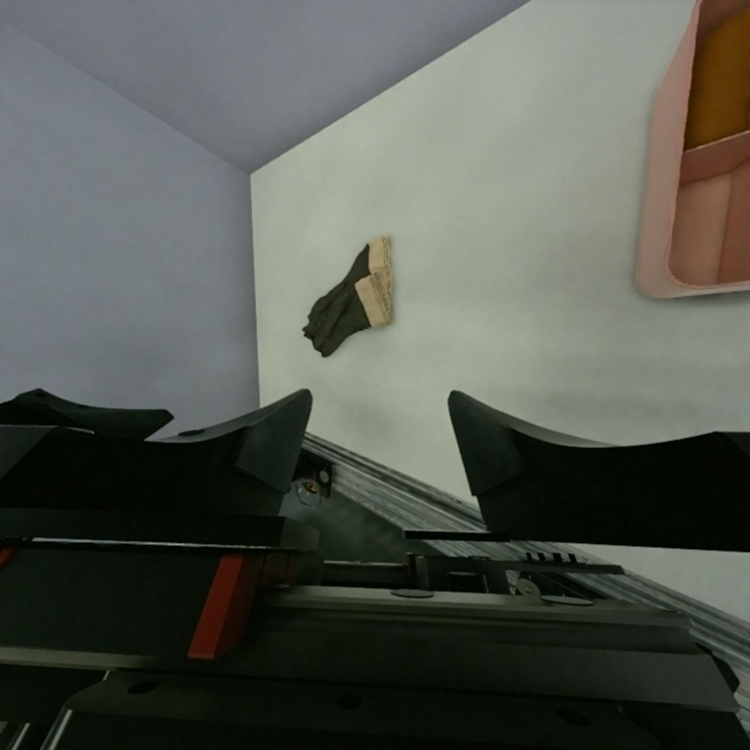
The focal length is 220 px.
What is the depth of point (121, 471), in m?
0.045
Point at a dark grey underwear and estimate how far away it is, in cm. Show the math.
Position in the image: (340, 315)
Edges: (319, 351), (391, 269)
Size in the image = sqrt((391 - 319)^2 + (351 - 269)^2) = 109 px
Physical size ≈ 25.1 cm
Depth = focal length * physical size / size in the image = 220 * 25.1 / 109 = 50.7 cm
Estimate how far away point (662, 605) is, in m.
0.290
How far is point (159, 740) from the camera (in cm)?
1.7
